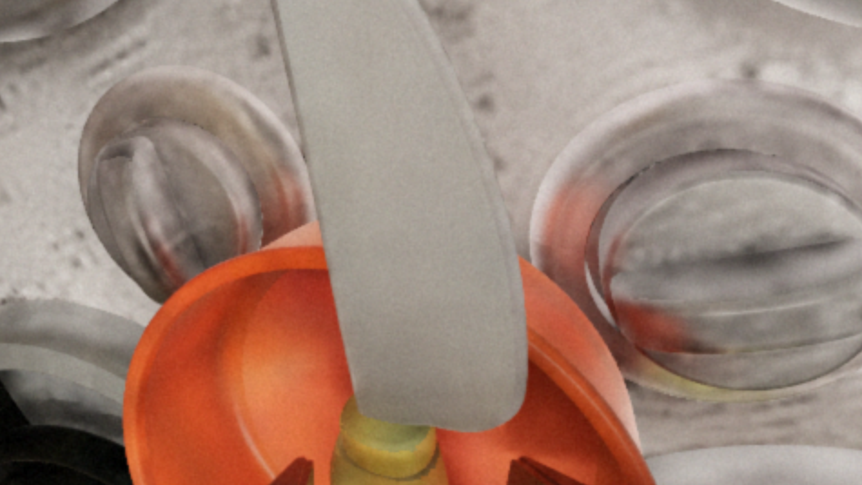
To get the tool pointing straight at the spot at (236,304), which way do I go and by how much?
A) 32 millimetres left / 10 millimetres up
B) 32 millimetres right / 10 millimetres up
A) 32 millimetres left / 10 millimetres up
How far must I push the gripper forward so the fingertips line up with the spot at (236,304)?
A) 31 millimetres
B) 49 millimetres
A) 31 millimetres
